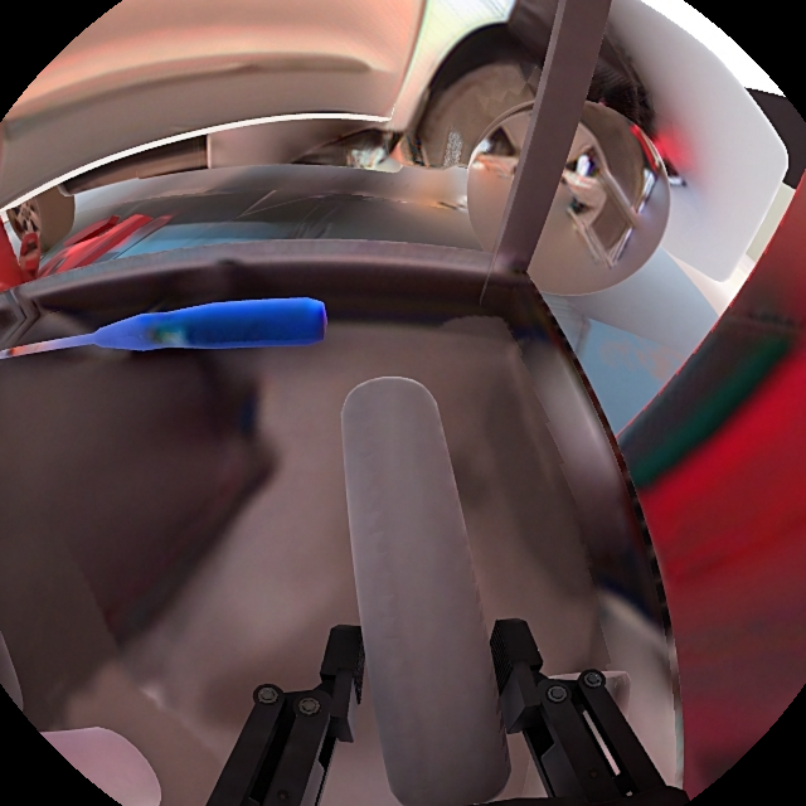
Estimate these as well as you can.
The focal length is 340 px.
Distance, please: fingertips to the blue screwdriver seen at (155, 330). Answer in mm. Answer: 227 mm
